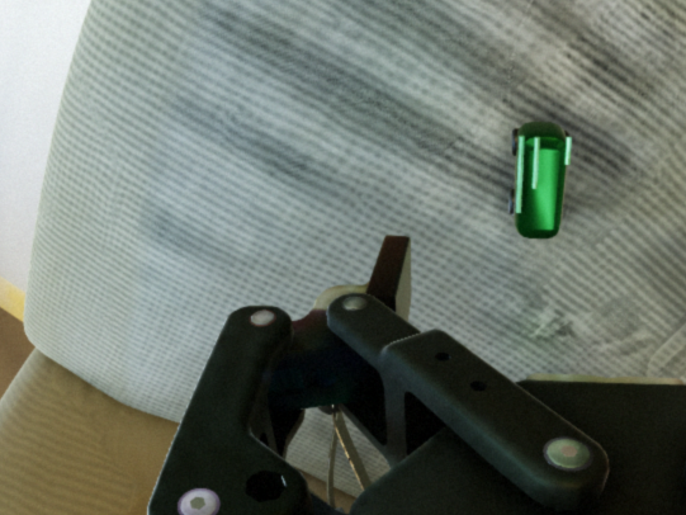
- Measure pixel (658,155) to the green toy @ (540,149), straight line. [inches] Number only.
= 3.0
- How far are pixel (394,401) and pixel (602,365) from each other? [inches] Number only.
= 11.8
- What's the distance between pixel (394,98) and pixel (367,0)? [inches] Number only.
= 2.0
- What's the range from the camera to pixel (394,98)? [inches] Number only.
= 10.7
- What's the z-distance of the green toy @ (540,149) from the camera? [inches] Number only.
= 9.5
- How do pixel (367,0) and pixel (504,409) compare, which is closer to the camera?
= pixel (504,409)
- Estimate, in the real 3D scene, the distance from pixel (504,409) to pixel (509,305). [inches] Number only.
= 10.8
- Where along the depth axis is pixel (658,155), counting from the camera? [inches] Number only.
= 10.1
